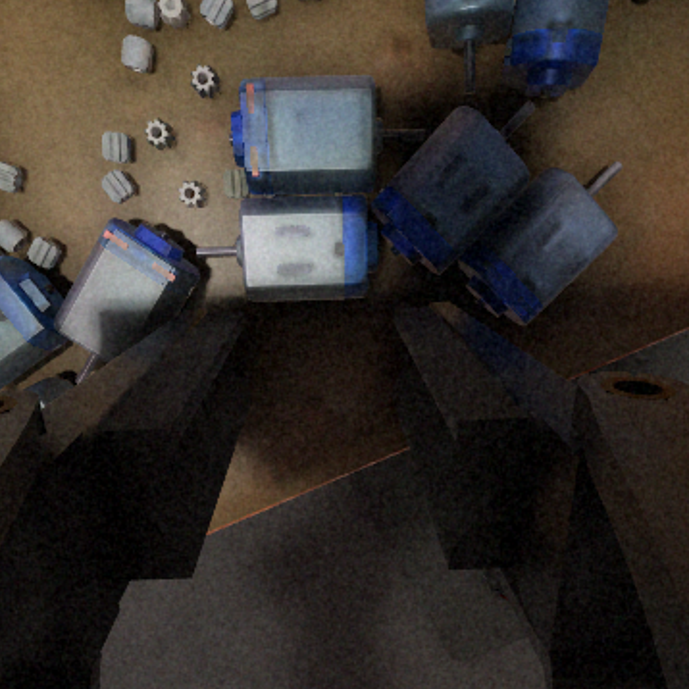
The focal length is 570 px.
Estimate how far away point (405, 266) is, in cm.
12.3
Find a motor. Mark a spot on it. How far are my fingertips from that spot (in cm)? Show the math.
Where the fingertips would meet: pixel (320, 355), depth: about 12.0 cm
Motor: pixel (274, 258), depth: about 10.7 cm
Ahead = object depth - fingertip depth = 10.7 - 12.0 = -1.3 cm
Right of the fingertips: about -0.8 cm
Down from the fingertips: about -1.7 cm
Distance = sqrt(ahead^2 + right^2 + down^2) = sqrt((-1.3)^2 + (-0.8)^2 + (-1.7)^2) = 2.3 cm
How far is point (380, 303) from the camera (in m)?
0.12
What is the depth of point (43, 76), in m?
0.11
